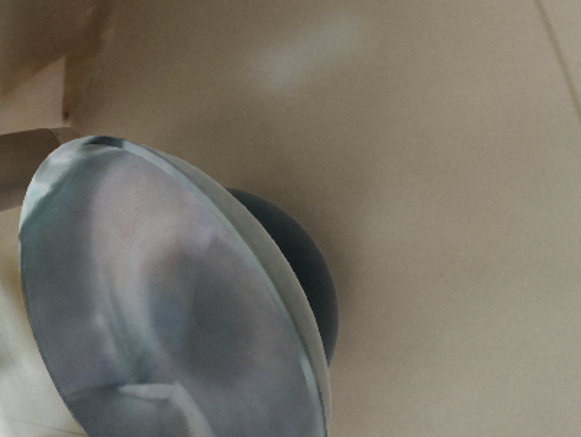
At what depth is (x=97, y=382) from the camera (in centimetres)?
22.6

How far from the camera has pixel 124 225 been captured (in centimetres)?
20.5

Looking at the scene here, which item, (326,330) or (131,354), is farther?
(131,354)

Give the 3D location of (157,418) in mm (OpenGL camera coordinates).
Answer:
(-69, -100, -222)

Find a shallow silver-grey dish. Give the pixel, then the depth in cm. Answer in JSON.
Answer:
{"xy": [176, 374], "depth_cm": 21.7}

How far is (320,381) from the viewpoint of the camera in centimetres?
12.5

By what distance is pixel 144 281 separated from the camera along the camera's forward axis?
21.3 cm

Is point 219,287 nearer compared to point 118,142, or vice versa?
point 118,142

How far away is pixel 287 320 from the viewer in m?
0.119

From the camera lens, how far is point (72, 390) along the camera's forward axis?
0.721 ft

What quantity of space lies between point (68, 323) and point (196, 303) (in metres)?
0.082

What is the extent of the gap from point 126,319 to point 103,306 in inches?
0.55

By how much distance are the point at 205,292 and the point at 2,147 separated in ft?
0.514

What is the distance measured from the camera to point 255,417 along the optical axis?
0.191m

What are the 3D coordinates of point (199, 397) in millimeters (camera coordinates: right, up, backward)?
(-44, -83, -211)

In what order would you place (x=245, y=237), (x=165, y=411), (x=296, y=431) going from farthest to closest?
(x=165, y=411)
(x=296, y=431)
(x=245, y=237)

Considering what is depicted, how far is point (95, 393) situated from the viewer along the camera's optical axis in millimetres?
225

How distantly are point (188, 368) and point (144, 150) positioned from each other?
11.9 cm
